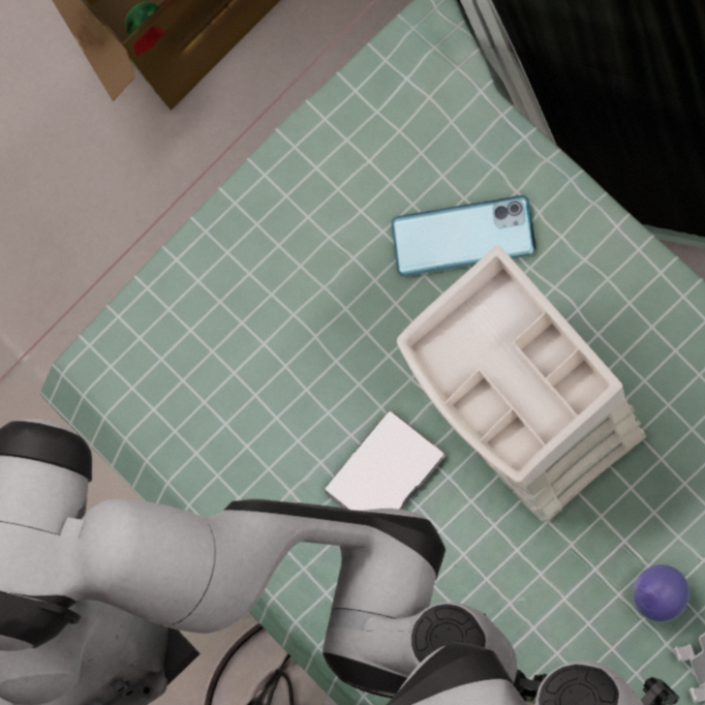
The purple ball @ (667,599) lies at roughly 3.40 m from the camera.
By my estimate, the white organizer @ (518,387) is 3.36 m from the camera.
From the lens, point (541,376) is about 3.32 m away.
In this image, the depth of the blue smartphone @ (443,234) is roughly 3.61 m.
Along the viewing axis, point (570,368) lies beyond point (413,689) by 0.56 m.
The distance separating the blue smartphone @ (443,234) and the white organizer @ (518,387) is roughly 0.32 m.
